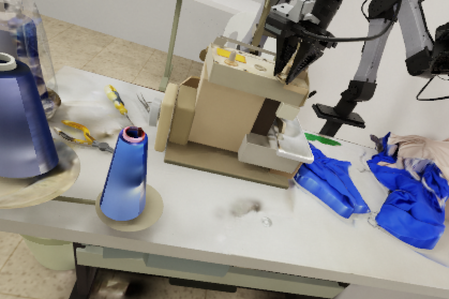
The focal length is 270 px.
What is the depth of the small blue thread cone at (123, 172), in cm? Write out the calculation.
Actual size ≈ 5.2 cm
Edge pixels: (109, 168), (146, 179)
Apparent size = √((146 - 109)² + (179 - 168)²) = 39 px
Distance from the camera = focal length × actual size / apparent size = 270 × 5.2 / 39 = 36.0 cm
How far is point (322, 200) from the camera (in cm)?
66.5
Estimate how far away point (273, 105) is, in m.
0.576
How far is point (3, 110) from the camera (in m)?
0.290
